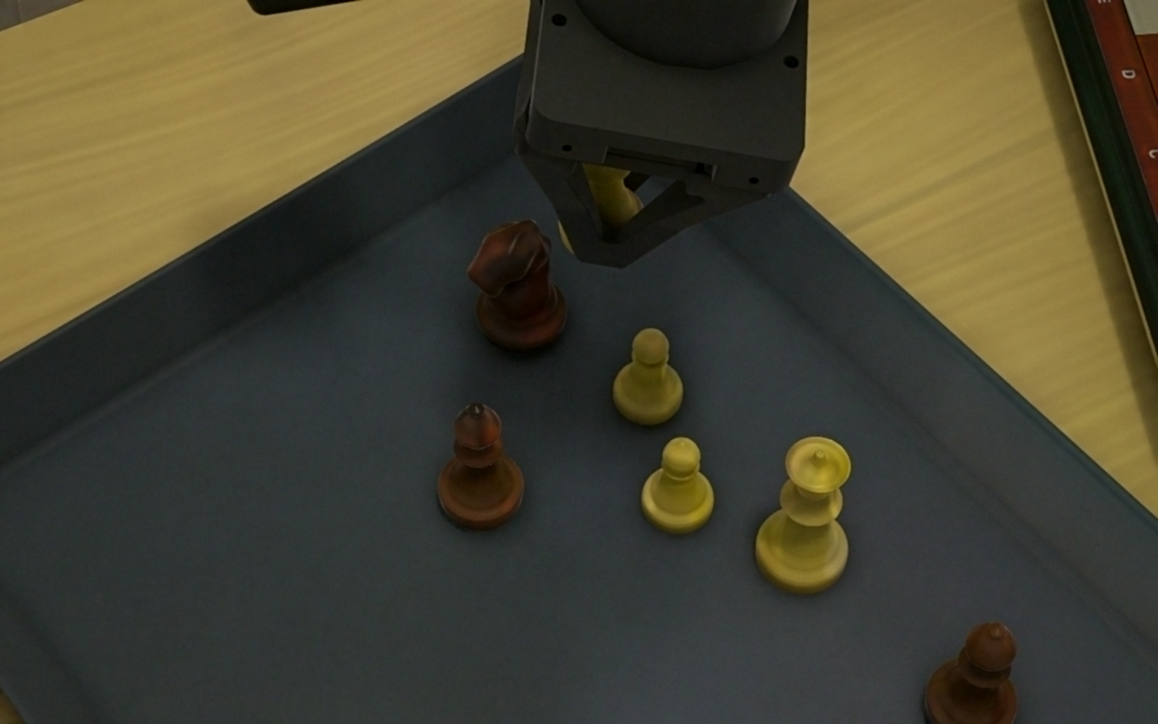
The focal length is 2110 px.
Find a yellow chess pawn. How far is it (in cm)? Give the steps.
Position in the image: (660, 385)
Opposite edges: (613, 388), (673, 369)
Apparent span = sqrt((673 - 613)^2 + (388 - 369)^2) = 63 px
Real span ≈ 2.0 cm
Depth = focal length * real span / apparent span = 2110 * 2.0 / 63 = 67.0 cm
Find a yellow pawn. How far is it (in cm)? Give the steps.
Position in the image: (687, 501)
Opposite edges: (641, 499), (705, 477)
Apparent span = sqrt((705 - 641)^2 + (499 - 477)^2) = 68 px
Real span ≈ 2.0 cm
Depth = focal length * real span / apparent span = 2110 * 2.0 / 68 = 62.1 cm
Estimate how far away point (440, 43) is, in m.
0.743
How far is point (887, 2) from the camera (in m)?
0.756
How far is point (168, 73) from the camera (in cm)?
73.4
